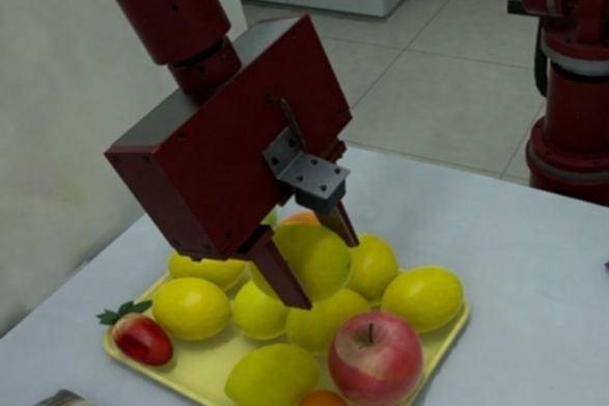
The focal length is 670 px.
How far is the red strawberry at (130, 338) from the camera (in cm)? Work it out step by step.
True size ≈ 4.3 cm
Edge pixels: (115, 346), (159, 325)
Size in pixels = sqrt((159 - 115)^2 + (346 - 325)^2) = 49 px
Distance = focal length * true size / size in pixels = 670 * 4.3 / 49 = 58.8 cm
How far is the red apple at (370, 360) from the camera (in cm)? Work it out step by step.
True size ≈ 7.9 cm
Edge pixels: (329, 375), (421, 344)
Size in pixels = sqrt((421 - 329)^2 + (375 - 344)^2) = 97 px
Distance = focal length * true size / size in pixels = 670 * 7.9 / 97 = 54.6 cm
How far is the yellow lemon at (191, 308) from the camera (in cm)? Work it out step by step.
True size ≈ 5.8 cm
Edge pixels: (191, 277), (191, 339)
Size in pixels = 339 - 277 = 62 px
Distance = focal length * true size / size in pixels = 670 * 5.8 / 62 = 62.7 cm
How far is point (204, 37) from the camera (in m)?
0.344
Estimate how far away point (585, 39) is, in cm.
73.1
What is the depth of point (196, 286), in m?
0.625
